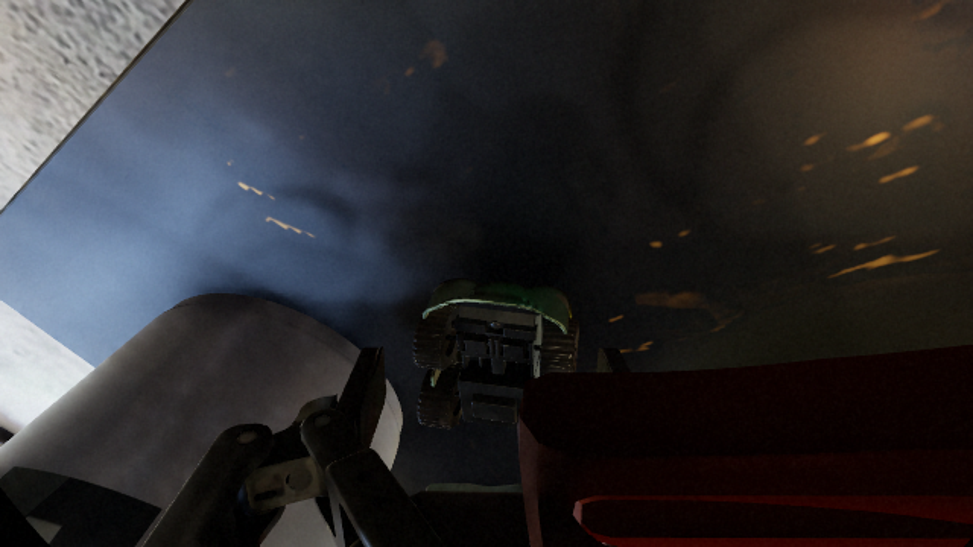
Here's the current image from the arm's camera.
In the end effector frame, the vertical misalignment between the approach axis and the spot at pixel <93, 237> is 0.017m up.
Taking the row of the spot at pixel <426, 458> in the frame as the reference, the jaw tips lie above it.
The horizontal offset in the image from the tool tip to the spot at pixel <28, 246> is 0.259m left.
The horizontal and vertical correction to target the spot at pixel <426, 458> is 0.042m left and 0.140m down.
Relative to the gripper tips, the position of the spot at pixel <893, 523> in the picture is lower.
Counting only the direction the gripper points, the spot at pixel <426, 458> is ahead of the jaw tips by 0.100m.
